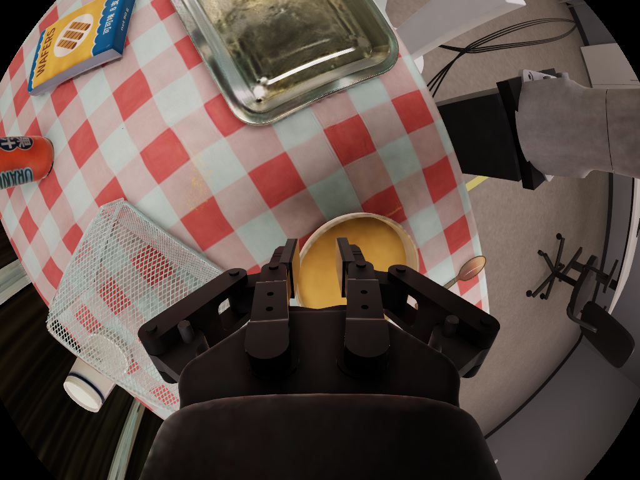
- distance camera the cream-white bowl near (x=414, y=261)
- Close to 21.7 cm.
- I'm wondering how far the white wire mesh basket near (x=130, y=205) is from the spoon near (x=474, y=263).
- I'd say 43.1 cm.
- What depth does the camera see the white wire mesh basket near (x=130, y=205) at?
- That's 19.3 cm.
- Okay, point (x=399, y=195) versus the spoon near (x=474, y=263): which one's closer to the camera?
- Point (x=399, y=195).
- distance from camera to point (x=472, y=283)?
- About 31.9 cm from the camera.
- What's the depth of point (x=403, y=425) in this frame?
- I'd estimate 2.3 cm.
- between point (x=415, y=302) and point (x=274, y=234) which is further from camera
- Point (x=415, y=302) sits farther back.
